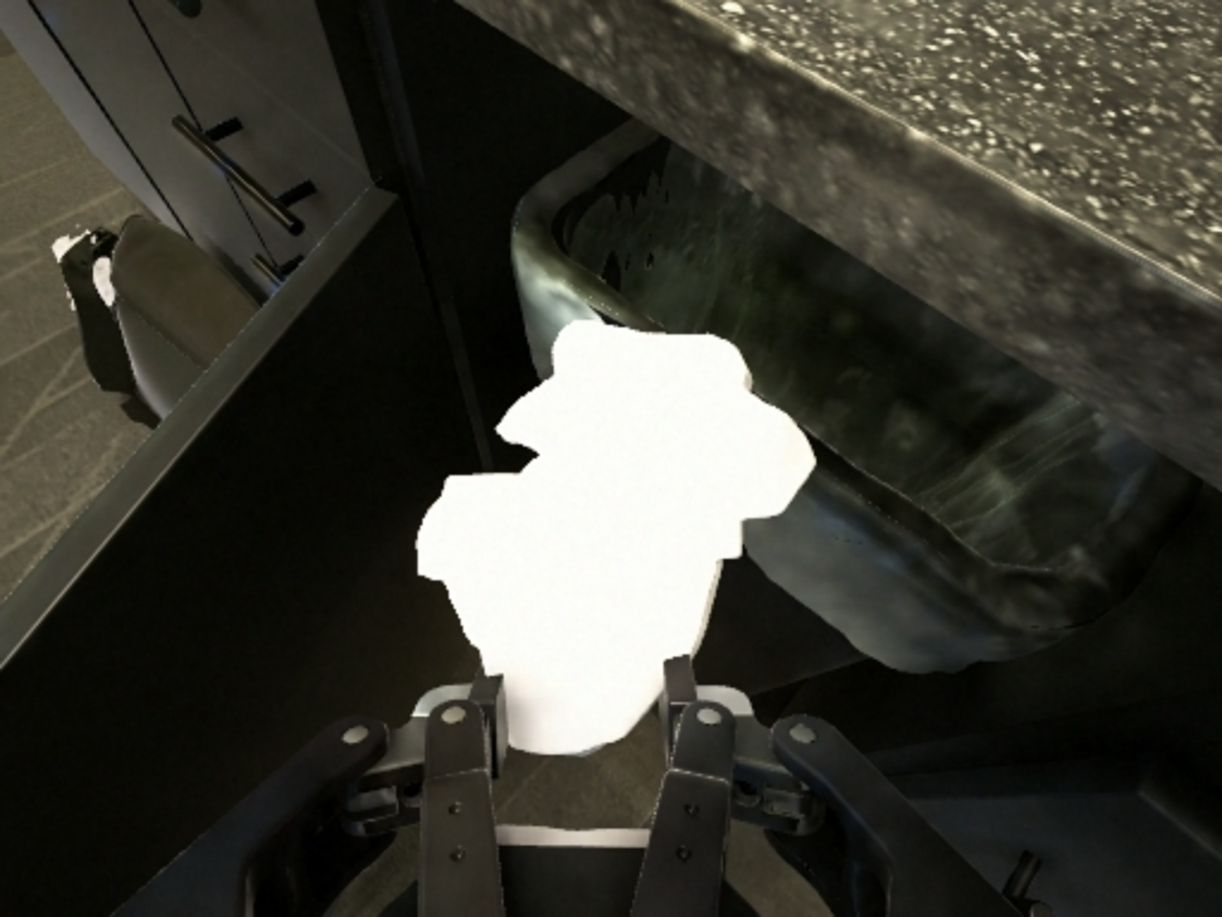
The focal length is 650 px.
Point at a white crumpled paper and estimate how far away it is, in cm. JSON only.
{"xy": [585, 545], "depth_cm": 16.5}
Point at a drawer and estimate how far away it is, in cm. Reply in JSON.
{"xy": [268, 137], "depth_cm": 46.5}
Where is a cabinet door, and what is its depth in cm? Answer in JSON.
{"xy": [163, 204], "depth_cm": 99.6}
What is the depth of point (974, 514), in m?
0.513
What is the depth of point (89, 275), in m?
0.923
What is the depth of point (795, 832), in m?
0.131
